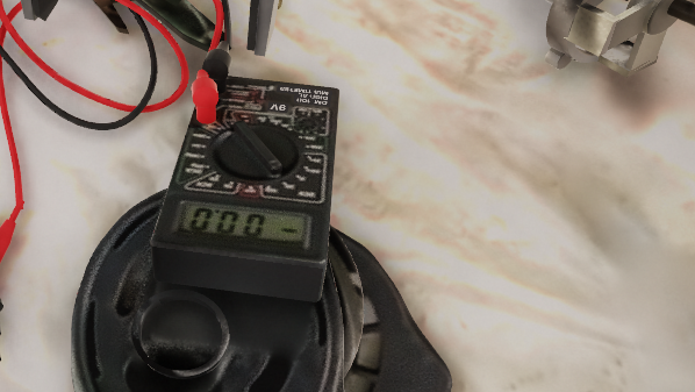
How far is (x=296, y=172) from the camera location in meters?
0.293

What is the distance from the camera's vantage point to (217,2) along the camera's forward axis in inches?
14.21

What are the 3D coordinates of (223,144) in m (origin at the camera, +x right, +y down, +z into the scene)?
(-0.055, -0.023, 0.300)

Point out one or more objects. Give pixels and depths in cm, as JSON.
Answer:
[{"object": "black multimeter", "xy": [257, 136], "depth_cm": 30.1}]

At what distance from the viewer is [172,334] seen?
27.4 centimetres

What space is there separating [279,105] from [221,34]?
0.063m

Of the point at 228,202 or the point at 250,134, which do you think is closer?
the point at 228,202

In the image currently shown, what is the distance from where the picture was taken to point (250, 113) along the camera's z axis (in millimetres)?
320

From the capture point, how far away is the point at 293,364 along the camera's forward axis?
0.275 metres

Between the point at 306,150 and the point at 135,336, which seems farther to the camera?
the point at 306,150

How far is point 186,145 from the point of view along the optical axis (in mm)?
296

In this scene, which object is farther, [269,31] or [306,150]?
[306,150]

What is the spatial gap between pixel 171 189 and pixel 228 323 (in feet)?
0.199

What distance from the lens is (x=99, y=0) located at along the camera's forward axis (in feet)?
1.204

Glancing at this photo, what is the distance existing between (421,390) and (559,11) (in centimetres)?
19.0

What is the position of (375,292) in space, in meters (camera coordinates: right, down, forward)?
(0.013, 0.044, 0.317)

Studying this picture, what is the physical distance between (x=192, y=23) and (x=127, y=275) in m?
0.147

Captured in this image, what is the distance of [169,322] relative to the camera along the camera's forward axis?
27.6 cm
